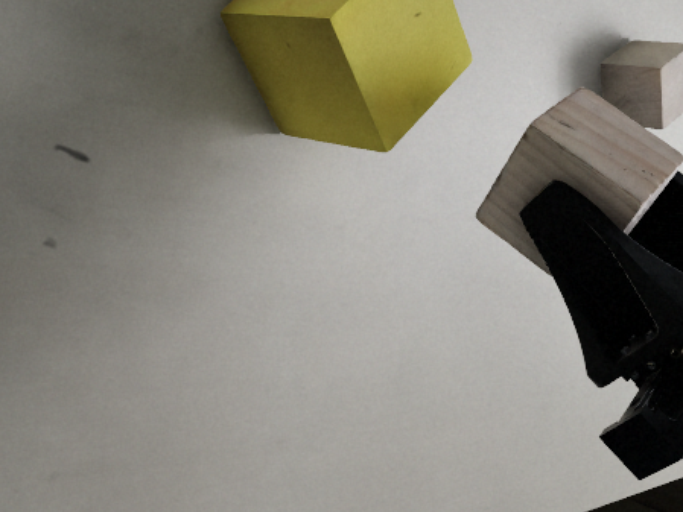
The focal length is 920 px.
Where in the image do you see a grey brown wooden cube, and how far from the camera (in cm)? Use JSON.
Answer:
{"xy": [625, 158], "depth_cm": 34.0}

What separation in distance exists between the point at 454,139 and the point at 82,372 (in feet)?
0.738

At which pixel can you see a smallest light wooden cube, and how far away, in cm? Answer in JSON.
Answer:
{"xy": [644, 88], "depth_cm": 54.1}

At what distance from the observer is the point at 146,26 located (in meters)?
0.329

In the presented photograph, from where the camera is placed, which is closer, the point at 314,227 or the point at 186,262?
the point at 186,262

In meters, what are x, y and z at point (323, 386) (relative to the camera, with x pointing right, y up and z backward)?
(-0.009, -0.062, -0.439)

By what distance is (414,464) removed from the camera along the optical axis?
50.6 cm

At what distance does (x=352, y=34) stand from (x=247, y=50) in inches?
2.16

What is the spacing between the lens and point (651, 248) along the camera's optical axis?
384mm

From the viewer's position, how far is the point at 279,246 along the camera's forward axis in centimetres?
39.9

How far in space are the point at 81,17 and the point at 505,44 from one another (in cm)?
24.8

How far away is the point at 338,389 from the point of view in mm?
447

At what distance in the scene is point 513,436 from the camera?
575mm

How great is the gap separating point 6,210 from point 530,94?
0.305 meters

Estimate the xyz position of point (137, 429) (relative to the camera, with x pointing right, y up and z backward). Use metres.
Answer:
(-0.081, -0.069, -0.365)

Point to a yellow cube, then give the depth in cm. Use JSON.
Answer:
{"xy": [323, 41], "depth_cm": 32.1}

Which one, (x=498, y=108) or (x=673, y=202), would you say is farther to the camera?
(x=498, y=108)

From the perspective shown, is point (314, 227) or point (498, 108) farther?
point (498, 108)

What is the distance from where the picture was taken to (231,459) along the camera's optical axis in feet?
1.332

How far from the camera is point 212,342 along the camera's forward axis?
0.383 meters
